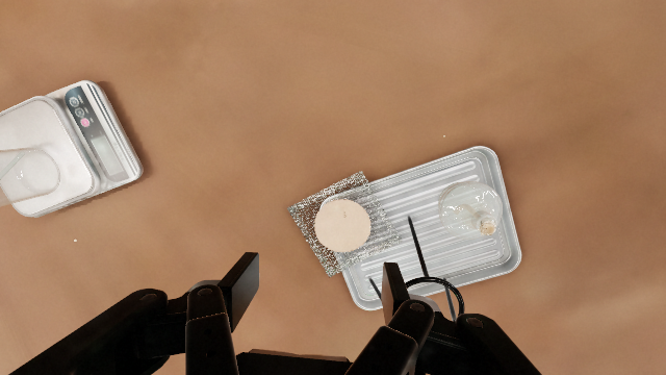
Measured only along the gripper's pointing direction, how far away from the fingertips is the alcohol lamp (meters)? 0.176
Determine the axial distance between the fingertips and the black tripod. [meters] 0.144
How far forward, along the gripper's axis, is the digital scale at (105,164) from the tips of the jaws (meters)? 0.242
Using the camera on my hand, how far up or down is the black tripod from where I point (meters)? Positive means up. -0.118
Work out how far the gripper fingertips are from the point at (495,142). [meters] 0.346
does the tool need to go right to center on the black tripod yes
